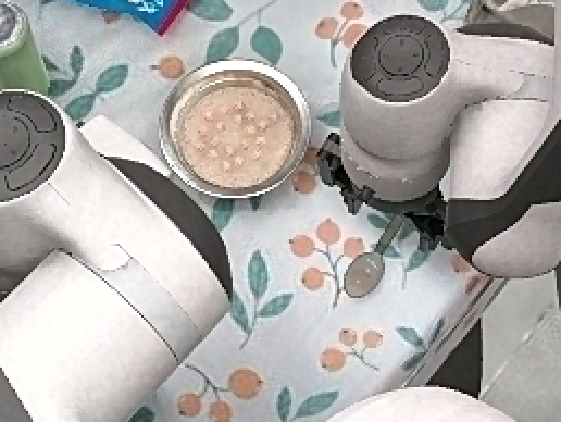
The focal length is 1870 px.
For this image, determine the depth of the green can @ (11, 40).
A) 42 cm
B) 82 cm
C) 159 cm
C)
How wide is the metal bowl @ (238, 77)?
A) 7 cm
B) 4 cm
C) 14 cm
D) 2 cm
C)
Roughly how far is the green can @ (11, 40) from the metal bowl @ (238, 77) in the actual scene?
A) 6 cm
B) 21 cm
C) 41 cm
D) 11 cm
B)
